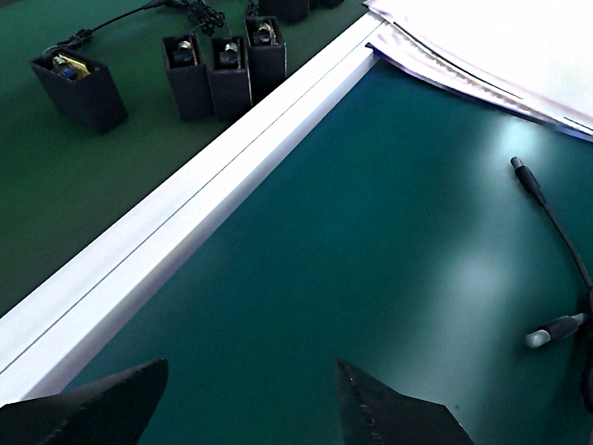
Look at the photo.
farther from viewpoint the white rail seen at (x=21, y=362) vs the plug housing seen at (x=90, y=96) = The plug housing.
farther target (pixel (x=328, y=32), pixel (x=285, y=108)) = Pixel (x=328, y=32).
measured distance pixel (x=496, y=269) to the plug housing seen at (x=90, y=96) = 10.4 in.
which nearer pixel (x=496, y=269) or pixel (x=533, y=128) = Pixel (x=496, y=269).
line length the white rail seen at (x=21, y=362) to pixel (x=296, y=252) = 4.9 in.
pixel (x=375, y=261) range from camera = 7.3 in.
